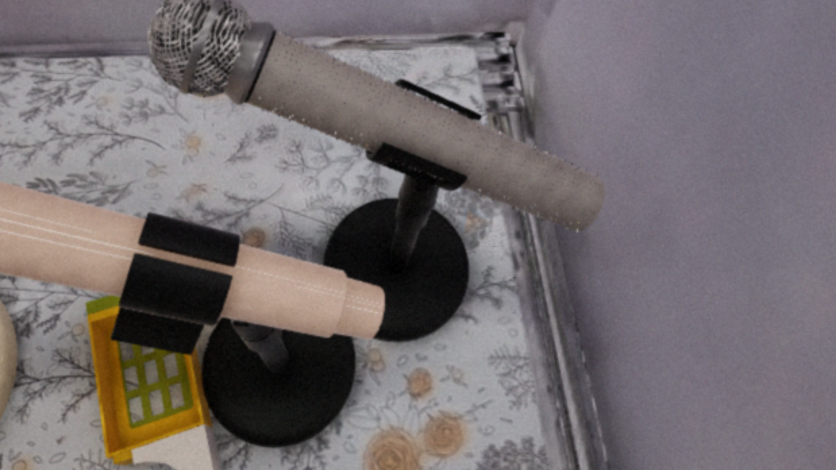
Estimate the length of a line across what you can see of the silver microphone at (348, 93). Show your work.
Physical size ≈ 23.0 cm
Opposite edges: (149, 23), (603, 183)
Size in pixels = sqrt((603 - 149)^2 + (183 - 23)^2) = 481 px
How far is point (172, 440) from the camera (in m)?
0.42
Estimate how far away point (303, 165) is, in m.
0.56
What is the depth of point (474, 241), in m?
0.53
